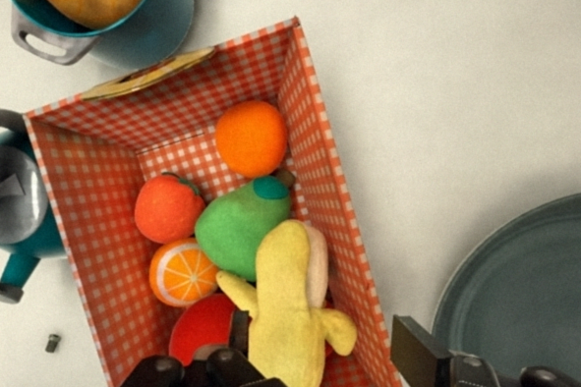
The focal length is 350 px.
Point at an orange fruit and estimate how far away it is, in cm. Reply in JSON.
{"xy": [239, 137], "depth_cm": 25.0}
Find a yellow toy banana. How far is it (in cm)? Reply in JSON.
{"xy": [286, 302], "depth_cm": 20.2}
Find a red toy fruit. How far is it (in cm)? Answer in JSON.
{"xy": [159, 217], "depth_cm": 25.7}
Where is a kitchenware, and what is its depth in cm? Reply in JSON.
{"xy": [14, 195], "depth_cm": 25.0}
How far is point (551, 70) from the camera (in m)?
0.276
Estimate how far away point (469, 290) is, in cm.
29.3
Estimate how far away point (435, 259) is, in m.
0.299
